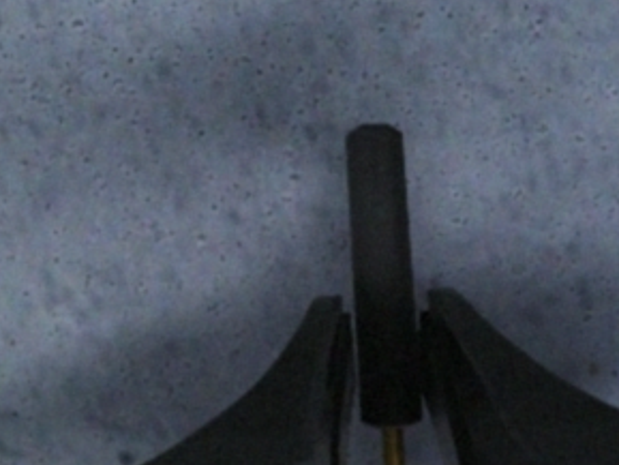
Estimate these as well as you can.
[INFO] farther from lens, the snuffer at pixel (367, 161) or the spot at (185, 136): the spot at (185, 136)
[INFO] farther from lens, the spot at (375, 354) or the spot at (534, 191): the spot at (534, 191)
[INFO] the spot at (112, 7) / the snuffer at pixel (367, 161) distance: 4 inches
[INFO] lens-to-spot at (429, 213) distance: 7 inches
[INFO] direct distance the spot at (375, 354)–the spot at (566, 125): 4 inches
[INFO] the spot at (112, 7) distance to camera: 7 inches
